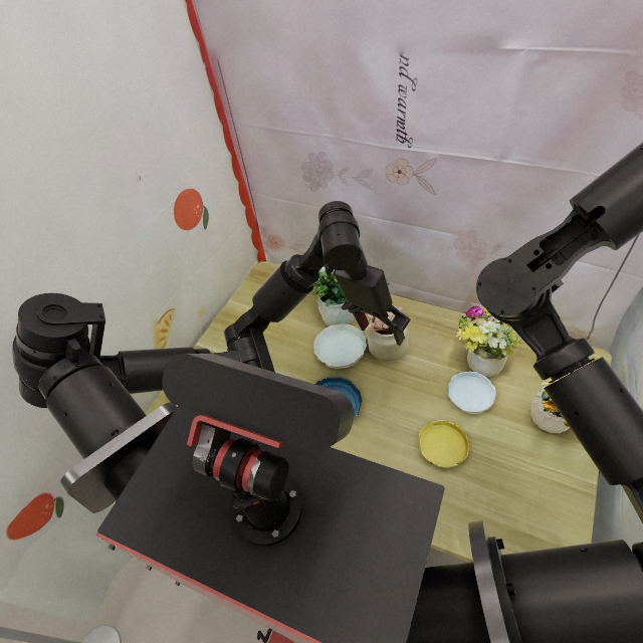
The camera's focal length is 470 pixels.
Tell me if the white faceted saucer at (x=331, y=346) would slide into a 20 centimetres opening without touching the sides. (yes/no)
Yes.
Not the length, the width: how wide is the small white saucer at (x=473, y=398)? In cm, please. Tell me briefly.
Roughly 10.8 centimetres.
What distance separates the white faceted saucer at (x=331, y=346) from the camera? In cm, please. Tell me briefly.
124.7 centimetres, roughly.
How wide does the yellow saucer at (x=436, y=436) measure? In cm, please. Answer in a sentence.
That'd be about 10.7 centimetres.
